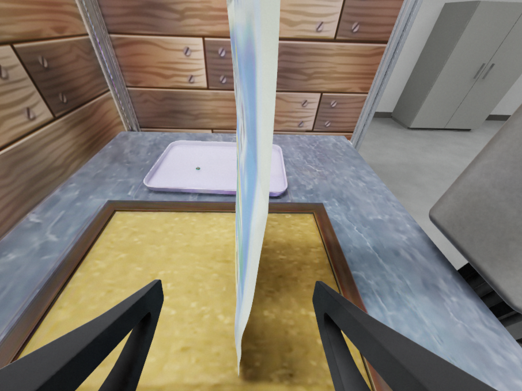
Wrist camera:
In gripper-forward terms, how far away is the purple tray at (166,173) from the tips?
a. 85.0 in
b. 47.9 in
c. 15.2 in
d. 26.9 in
c
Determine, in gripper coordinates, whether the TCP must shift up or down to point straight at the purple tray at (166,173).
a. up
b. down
b
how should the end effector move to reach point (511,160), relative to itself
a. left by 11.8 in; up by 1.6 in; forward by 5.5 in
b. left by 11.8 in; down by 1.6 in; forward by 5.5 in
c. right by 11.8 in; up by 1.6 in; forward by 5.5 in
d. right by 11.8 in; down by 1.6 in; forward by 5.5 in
c
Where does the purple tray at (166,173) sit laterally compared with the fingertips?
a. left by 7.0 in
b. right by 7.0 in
a
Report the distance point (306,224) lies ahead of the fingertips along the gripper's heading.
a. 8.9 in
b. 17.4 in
a
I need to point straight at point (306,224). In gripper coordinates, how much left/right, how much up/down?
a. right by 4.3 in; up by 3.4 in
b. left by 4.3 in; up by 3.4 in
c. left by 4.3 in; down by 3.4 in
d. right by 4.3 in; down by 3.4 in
d
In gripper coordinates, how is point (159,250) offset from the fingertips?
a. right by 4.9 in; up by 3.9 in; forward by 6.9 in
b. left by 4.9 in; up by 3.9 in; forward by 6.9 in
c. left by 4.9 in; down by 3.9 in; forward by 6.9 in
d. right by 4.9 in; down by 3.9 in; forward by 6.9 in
c
